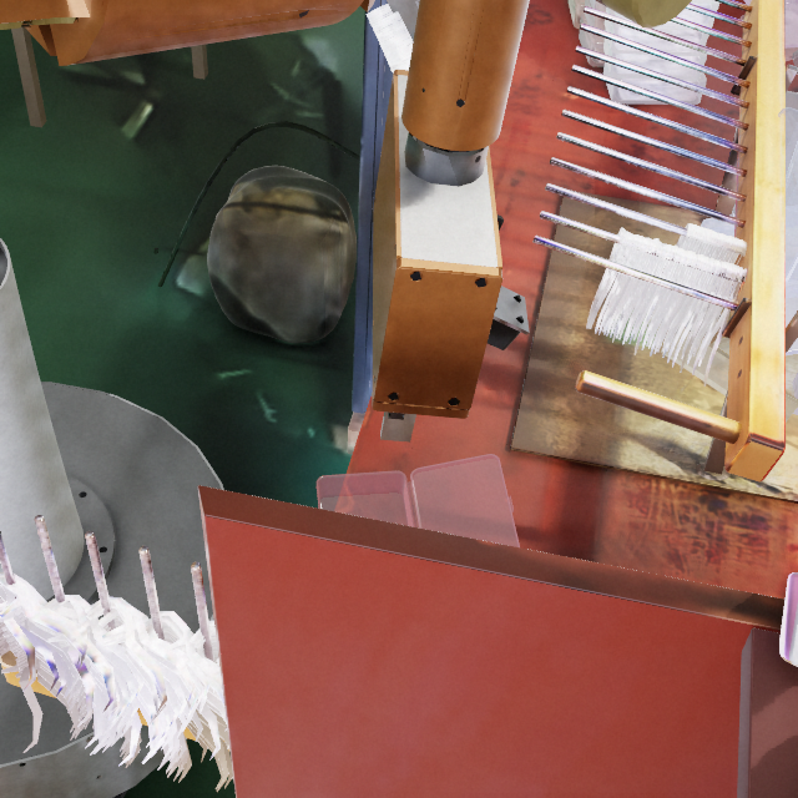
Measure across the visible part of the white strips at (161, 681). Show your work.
Actual size ≈ 9.3 cm
Edges: (138, 609), (190, 767)
Size in pixels = √((190 − 138)² + (767 − 609)²) = 166 px
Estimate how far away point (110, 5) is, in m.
0.305
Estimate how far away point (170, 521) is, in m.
1.471
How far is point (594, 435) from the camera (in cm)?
87.5
